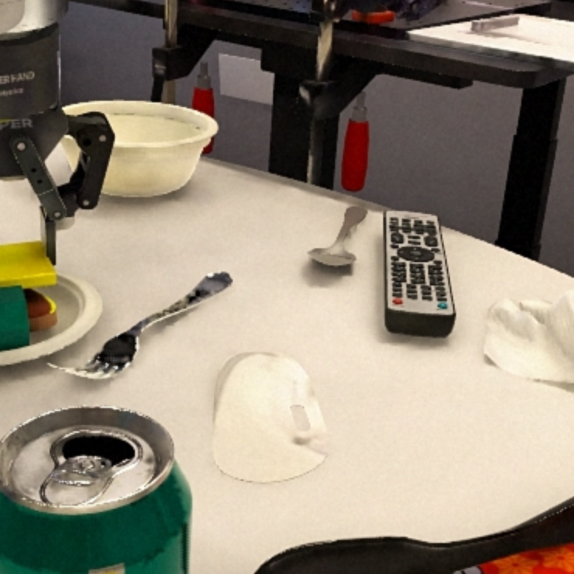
The z-distance from the camera to the spot at (107,267) is 0.72 metres.
The z-distance from the camera to the remote control @ (410,301) is 0.64 metres.
The spot at (200,214) has a depth from the camera of 0.83 metres.
Of the two, the spot at (562,217) and the spot at (428,529), the one nearest the camera is the spot at (428,529).
